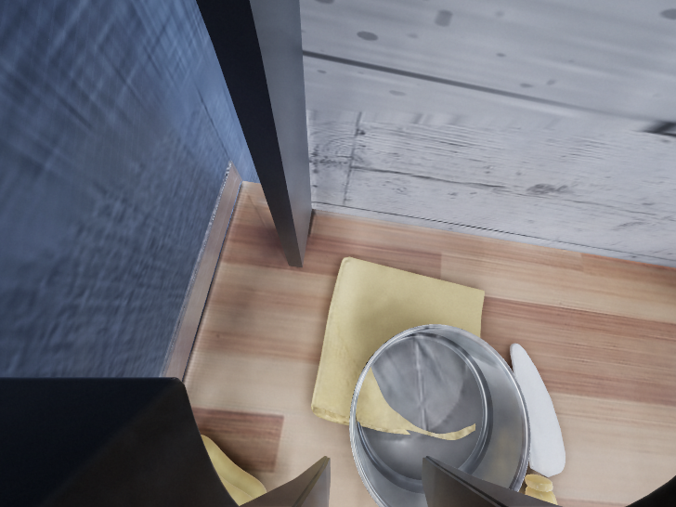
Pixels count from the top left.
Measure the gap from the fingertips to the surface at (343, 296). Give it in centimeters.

9.3 centimetres

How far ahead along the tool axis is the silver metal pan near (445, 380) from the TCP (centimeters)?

6.6 centimetres

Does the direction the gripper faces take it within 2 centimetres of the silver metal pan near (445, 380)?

Nope

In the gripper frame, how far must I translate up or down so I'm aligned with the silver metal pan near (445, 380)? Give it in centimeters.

Down by 1.3 centimetres

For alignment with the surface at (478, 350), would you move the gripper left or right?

Right

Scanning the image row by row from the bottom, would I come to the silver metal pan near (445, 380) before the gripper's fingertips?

Nope

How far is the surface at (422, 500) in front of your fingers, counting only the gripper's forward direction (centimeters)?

2.9 centimetres

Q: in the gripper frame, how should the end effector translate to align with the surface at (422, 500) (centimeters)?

Right by 2.9 centimetres, down by 5.9 centimetres

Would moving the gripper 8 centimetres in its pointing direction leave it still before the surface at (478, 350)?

Nope

